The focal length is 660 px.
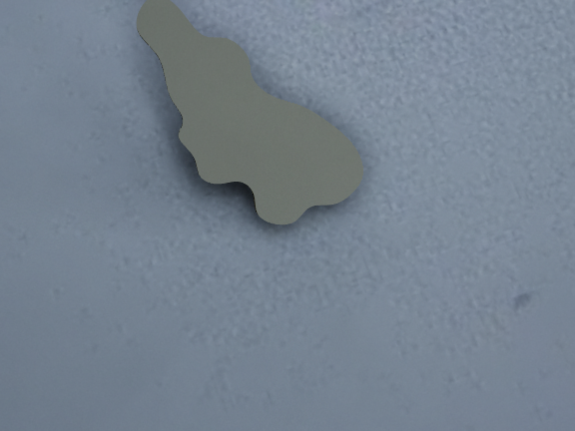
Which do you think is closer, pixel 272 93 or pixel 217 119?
pixel 217 119

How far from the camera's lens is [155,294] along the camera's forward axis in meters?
0.20

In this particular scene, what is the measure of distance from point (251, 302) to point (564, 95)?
125mm

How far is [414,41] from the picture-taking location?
0.723ft

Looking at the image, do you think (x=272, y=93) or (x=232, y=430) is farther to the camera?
(x=272, y=93)

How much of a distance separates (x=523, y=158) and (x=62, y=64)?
15.2cm

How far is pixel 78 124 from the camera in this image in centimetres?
20.8

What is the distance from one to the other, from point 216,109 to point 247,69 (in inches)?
0.58

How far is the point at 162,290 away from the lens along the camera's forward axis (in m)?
0.20

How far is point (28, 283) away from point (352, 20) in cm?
13.3

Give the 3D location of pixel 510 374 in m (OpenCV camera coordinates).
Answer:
(0.067, 0.048, 0.199)

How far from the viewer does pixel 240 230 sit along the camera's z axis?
204mm

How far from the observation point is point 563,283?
0.20 metres

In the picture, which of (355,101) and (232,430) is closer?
(232,430)

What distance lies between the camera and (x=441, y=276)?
0.669 feet

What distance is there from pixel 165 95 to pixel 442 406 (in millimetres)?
129

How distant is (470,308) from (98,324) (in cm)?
11.2

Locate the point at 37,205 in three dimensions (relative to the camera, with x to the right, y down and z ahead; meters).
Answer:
(-0.076, -0.003, 0.202)

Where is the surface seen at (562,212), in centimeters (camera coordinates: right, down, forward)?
(8.8, -0.1, 21.0)

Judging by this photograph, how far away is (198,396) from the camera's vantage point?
0.19 m

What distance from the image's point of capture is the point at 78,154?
20.6 cm
